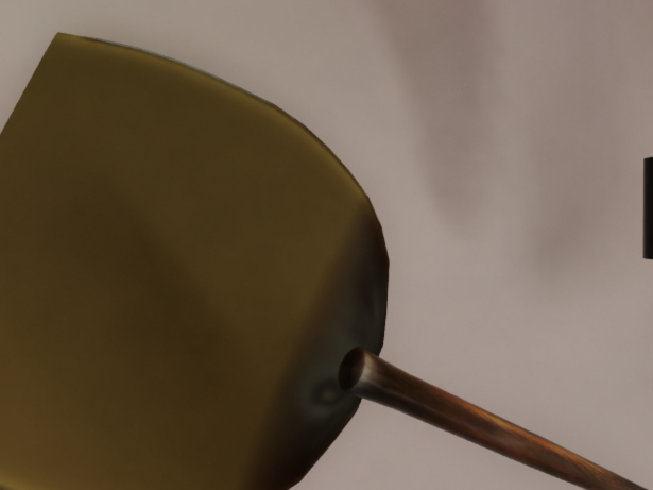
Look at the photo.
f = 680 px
Estimate how far from the lens point [100, 320] is. Reply in plain English. -> Point [100, 320] sits about 167 millimetres away.
Guess how far point [225, 210] is from the lens. Reply in plain English. -> 173 millimetres or so.
I want to know how far point [278, 130] is from the camera. Reply in plain English. -> Its depth is about 174 millimetres.
What depth would a depth sensor at the camera report for point [265, 208]? Reply in plain English. -> 172 millimetres or so.
